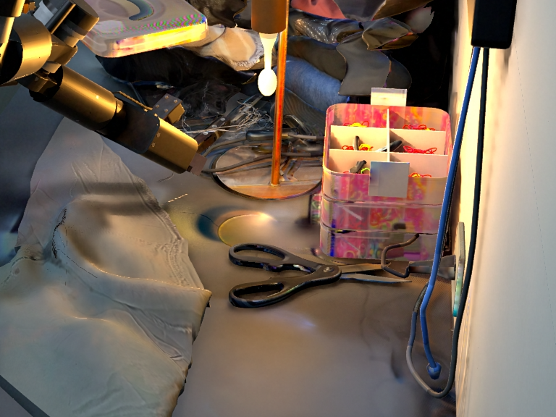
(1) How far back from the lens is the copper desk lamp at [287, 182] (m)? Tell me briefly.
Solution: Around 1.66 metres.
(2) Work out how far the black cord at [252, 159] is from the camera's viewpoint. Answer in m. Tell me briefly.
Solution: I'd say 1.68 metres.
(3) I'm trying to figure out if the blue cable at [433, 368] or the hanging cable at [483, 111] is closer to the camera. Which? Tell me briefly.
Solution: The hanging cable is the nearer one.
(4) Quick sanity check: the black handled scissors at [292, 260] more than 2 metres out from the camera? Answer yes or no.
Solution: no
